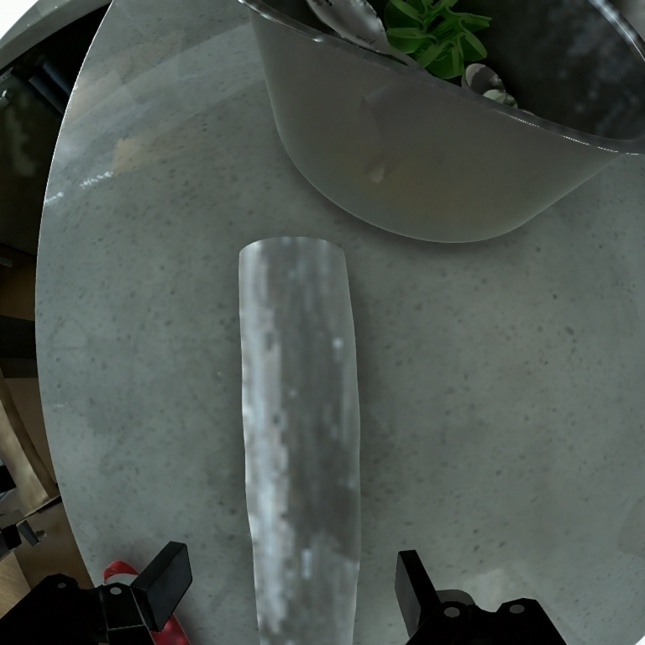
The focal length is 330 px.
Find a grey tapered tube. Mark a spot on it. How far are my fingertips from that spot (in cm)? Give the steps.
Where the fingertips would meet: pixel (291, 556), depth ~ 12.0 cm
Grey tapered tube: pixel (283, 273), depth ~ 10.5 cm
Ahead = object depth - fingertip depth = 10.5 - 12.0 = -1.5 cm
Right of the fingertips ~ 0.1 cm
Down from the fingertips ~ -11.6 cm
Total distance = sqrt(ahead**2 + right**2 + down**2) = sqrt((-1.5)**2 + 0.1**2 + (-11.6)**2) = 11.7 cm
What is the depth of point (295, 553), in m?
0.09
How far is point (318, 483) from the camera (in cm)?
9.5
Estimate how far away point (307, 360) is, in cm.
10.1
